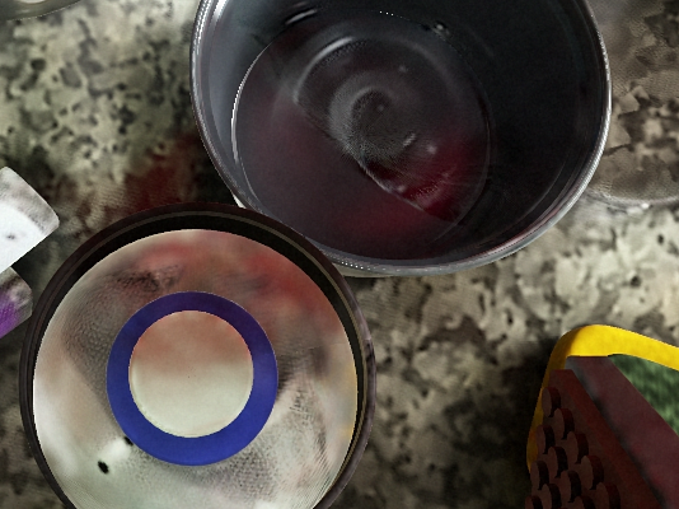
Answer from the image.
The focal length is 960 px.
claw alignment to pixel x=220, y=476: right: 0.003 metres, then down: 0.034 metres
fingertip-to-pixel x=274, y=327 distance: 0.043 metres
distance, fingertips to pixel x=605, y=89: 0.238 metres
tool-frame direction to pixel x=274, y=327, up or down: down
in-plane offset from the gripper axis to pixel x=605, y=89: right: 0.129 metres, then down: 0.017 metres
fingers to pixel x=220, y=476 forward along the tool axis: 0.025 metres
